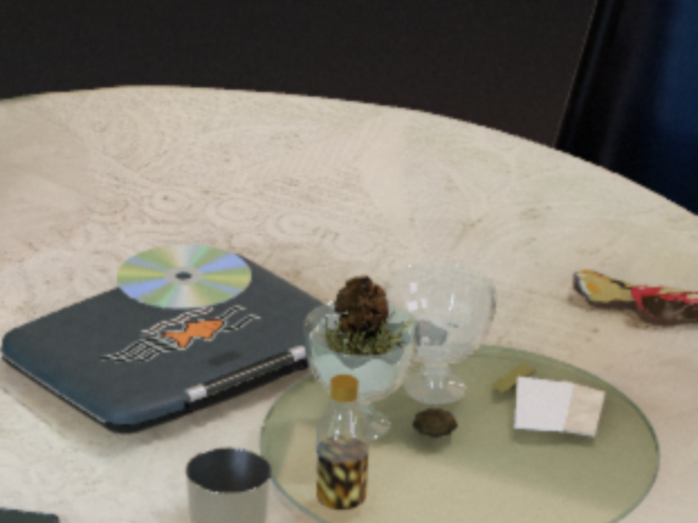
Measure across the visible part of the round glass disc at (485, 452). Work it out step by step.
True size ≈ 33.5 cm
Endpoints: (276, 487), (650, 425)
Apparent size = √((650 − 276)² + (487 − 425)²) = 379 px
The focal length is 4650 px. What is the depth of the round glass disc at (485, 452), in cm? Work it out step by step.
Depth = focal length × true size ÷ apparent size = 4650 × 33.5 ÷ 379 = 411.0 cm
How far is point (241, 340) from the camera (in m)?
4.04
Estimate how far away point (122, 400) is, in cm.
395.3
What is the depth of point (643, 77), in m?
4.57
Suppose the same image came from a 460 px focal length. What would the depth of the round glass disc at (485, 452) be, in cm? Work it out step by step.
Depth = focal length × true size ÷ apparent size = 460 × 33.5 ÷ 379 = 40.7 cm
